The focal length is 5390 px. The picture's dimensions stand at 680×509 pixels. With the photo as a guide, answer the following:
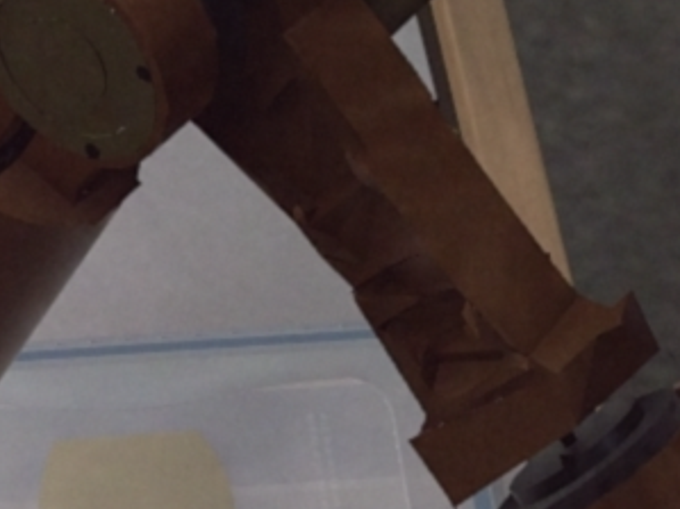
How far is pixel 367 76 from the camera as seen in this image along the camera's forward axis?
39.56 inches

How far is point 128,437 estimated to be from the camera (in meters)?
1.477

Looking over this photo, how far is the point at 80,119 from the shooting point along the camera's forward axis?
3.264ft

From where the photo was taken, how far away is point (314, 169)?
101.8 centimetres

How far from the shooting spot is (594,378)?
100.7 centimetres

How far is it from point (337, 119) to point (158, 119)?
38 millimetres

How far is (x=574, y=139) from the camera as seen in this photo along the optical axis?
2.444 metres

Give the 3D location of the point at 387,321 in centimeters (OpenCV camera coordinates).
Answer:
(0.9, 1.3, 103.6)

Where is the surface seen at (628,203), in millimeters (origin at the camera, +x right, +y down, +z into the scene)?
(130, -23, 2421)

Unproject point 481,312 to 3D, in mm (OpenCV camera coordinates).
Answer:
(26, 11, 1006)

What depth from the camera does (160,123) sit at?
3.219 feet

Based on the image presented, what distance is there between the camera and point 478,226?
3.320 feet

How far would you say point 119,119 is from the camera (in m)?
0.988
